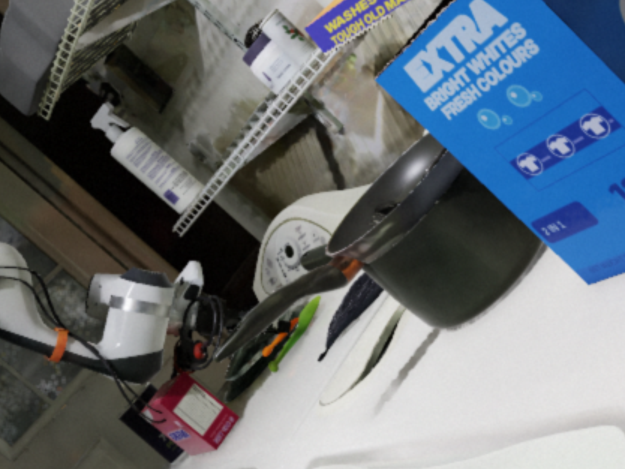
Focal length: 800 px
- depth to the long off-white lid at x=351, y=378: 0.953 m
- farther object (the frying pan at x=364, y=247 | the black pot holder at x=348, y=309): The black pot holder
- the white spray bottle at x=155, y=173 depth from viewpoint: 1.709 m
- the spot at x=336, y=438 depth: 0.891 m
- the spot at x=297, y=108 distance to camera: 1.720 m
- the pink sugar box at x=201, y=433 range from camera: 1.317 m
- the spot at x=469, y=174 distance from viewpoint: 0.765 m
